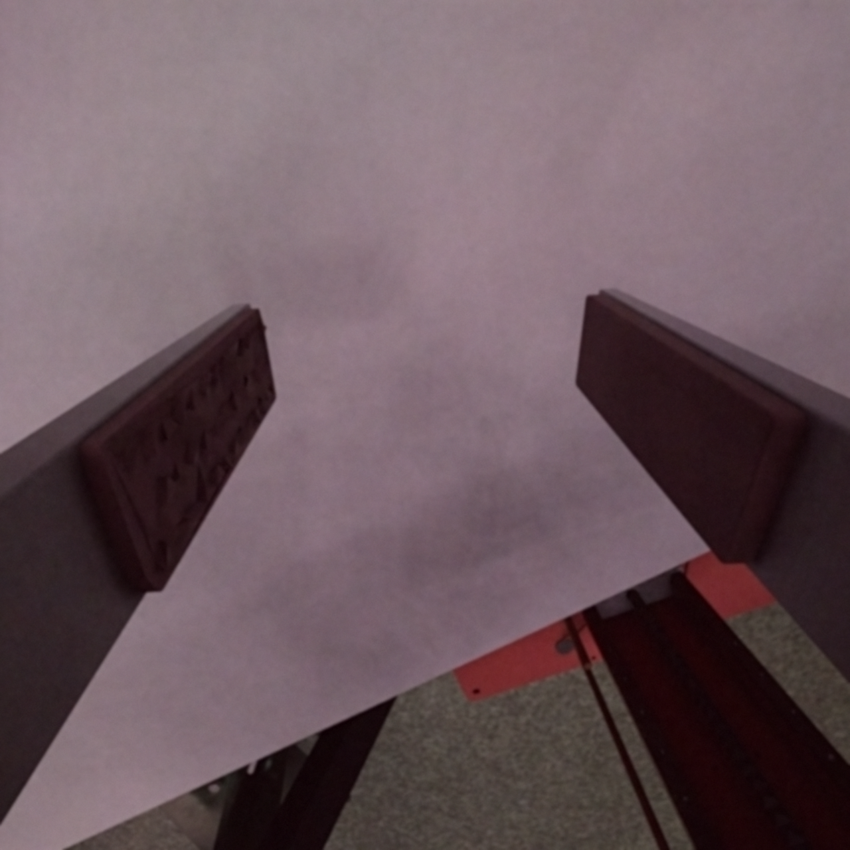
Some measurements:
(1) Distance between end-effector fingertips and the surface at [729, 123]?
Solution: 12.4cm away.
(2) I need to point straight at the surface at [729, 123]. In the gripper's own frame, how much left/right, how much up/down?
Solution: You'd move 9.2cm to the right and 4.5cm up.
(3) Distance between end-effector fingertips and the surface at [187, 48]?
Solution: 11.6cm away.
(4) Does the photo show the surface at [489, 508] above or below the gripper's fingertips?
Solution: The surface at [489, 508] appears below the gripper's fingertips in the photo.
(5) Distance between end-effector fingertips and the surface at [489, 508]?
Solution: 10.0cm away.
